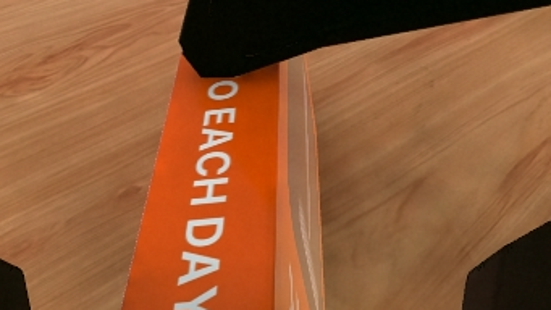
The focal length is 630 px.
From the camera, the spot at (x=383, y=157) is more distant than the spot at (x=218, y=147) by 147 millimetres.
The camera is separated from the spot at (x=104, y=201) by 249 millimetres.
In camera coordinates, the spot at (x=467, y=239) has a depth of 230 millimetres.
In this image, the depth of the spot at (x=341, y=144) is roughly 272 millimetres.
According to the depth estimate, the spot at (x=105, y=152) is 271 millimetres from the camera.
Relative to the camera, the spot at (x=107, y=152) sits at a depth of 271 millimetres.
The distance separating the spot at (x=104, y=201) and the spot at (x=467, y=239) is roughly 141 millimetres.
